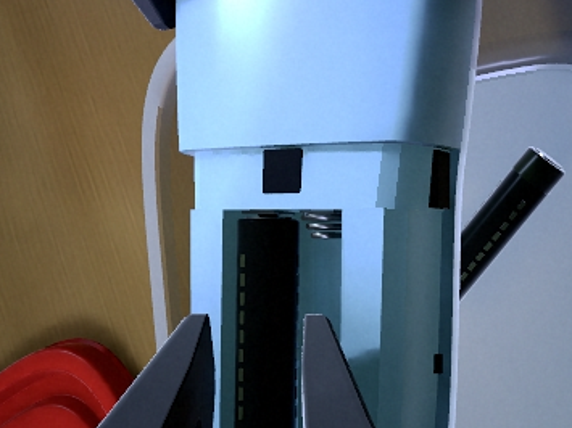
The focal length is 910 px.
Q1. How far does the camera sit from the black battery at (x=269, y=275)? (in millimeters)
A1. approximately 143 mm

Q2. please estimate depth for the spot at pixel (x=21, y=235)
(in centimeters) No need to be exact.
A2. approximately 29 cm

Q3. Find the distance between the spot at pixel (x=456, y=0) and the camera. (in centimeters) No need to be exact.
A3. approximately 14 cm

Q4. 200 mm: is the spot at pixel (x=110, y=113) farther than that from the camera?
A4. yes

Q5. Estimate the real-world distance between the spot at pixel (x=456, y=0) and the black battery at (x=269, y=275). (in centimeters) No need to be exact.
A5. approximately 5 cm

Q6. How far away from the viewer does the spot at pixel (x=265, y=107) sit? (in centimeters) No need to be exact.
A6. approximately 14 cm

